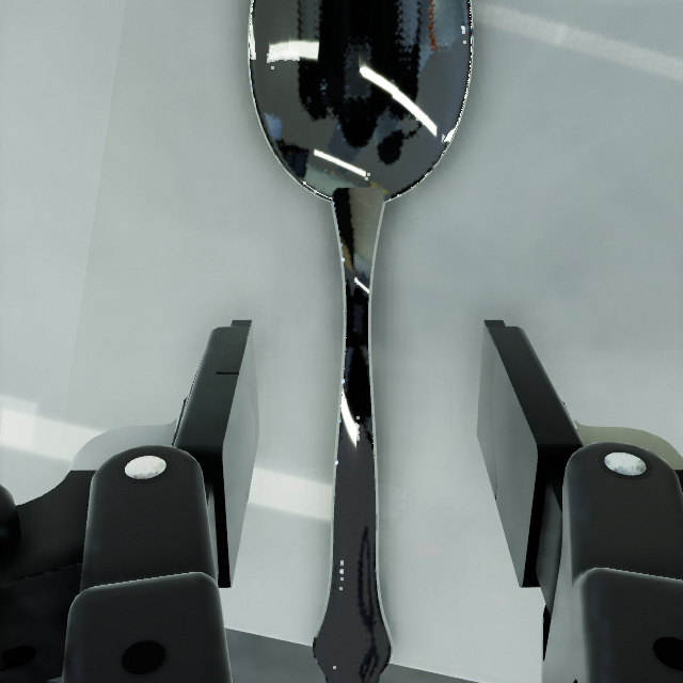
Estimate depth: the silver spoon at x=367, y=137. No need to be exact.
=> It's 0.13 metres away.
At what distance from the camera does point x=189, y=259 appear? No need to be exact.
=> The depth is 0.14 metres.
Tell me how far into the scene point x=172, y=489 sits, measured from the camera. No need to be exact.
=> Estimated at 0.08 metres.
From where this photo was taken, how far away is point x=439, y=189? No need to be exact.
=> I'd estimate 0.14 metres.
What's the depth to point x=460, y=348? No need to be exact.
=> About 0.15 metres.
